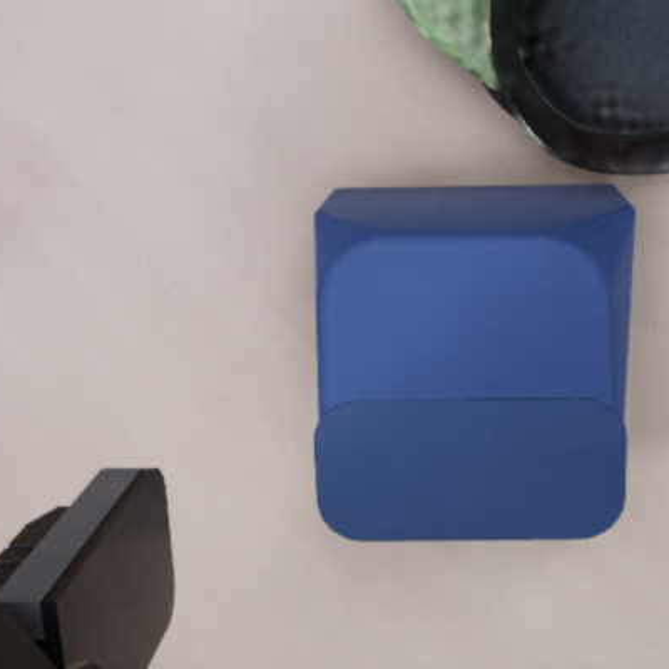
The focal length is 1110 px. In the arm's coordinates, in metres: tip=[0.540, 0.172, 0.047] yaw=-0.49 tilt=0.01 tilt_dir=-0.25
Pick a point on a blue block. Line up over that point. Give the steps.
Blue block: pixel (520, 290)
Going straight down, the gripper lands at: (488, 368)
Gap right in the image ≈ 0.006 m
Gap up in the image ≈ 0.016 m
Image right, in the arm's axes = (cos(yaw), sin(yaw)) = (cos(-0.49), sin(-0.49)) = (0.882, -0.471)
Image up, in the arm's axes = (-sin(yaw), cos(yaw)) = (0.471, 0.882)
Move = gap right × image right + gap up × image up = 0.006 × (0.882, -0.471) + 0.016 × (0.471, 0.882) = (0.013, 0.011) m
Target = tip + move = (0.540, 0.172) + (0.013, 0.011) = (0.553, 0.183) m
Length of the move = √(0.013² + 0.011²) = 0.017 m
Lined up before moving (within 0.02 m)? 0.017 < 0.02, so yes
